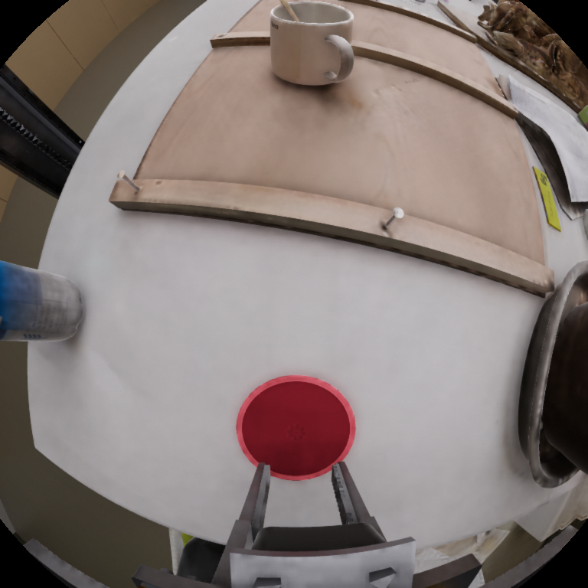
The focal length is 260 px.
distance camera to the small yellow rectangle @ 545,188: 19.9 cm
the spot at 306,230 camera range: 19.1 cm
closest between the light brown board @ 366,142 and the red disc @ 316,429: the red disc
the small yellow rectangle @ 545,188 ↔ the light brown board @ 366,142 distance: 26.7 cm
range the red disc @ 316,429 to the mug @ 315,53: 33.1 cm
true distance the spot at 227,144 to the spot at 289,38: 12.5 cm
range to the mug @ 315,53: 16.6 cm
